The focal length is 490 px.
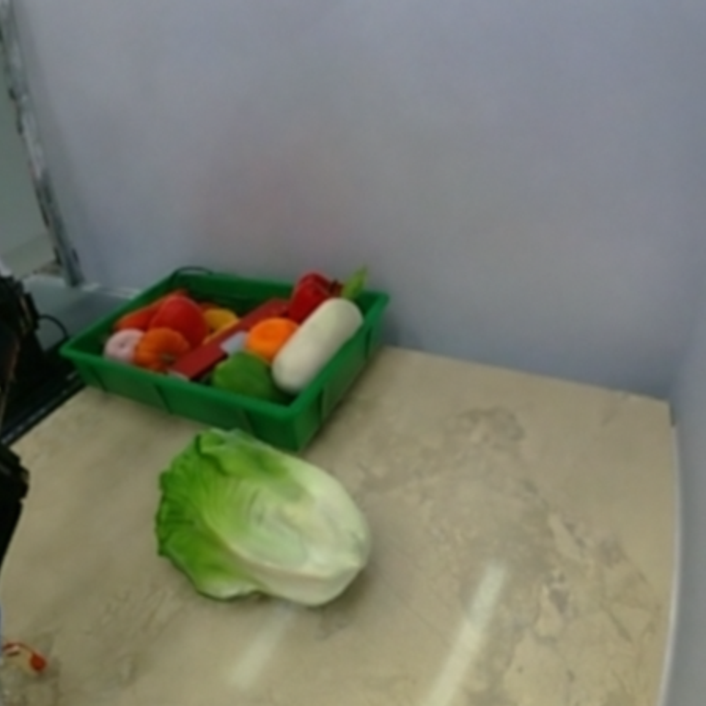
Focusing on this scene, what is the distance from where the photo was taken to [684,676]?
0.746 feet

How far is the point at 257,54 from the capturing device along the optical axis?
0.515 metres

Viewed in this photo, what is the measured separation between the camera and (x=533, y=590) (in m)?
0.325

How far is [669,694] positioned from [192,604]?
36.3cm

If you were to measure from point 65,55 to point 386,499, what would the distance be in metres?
0.838

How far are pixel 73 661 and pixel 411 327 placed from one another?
0.535 meters

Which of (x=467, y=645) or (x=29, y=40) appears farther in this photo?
(x=29, y=40)

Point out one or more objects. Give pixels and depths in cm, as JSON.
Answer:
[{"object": "green crate", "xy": [279, 428], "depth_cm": 45.4}, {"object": "white radish", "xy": [304, 343], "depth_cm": 47.7}]

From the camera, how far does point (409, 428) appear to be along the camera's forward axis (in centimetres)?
49.2

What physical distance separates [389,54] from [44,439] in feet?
1.964

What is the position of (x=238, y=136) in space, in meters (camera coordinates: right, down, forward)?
(-0.146, -0.287, 0.592)

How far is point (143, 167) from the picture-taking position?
0.691 metres

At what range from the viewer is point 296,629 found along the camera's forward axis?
0.316 metres

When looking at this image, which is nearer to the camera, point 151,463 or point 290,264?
point 151,463

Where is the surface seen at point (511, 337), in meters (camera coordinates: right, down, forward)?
(0.195, -0.019, 0.584)

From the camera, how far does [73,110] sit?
686 millimetres

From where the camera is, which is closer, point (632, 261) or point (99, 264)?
point (632, 261)

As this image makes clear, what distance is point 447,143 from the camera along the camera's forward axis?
0.491 metres
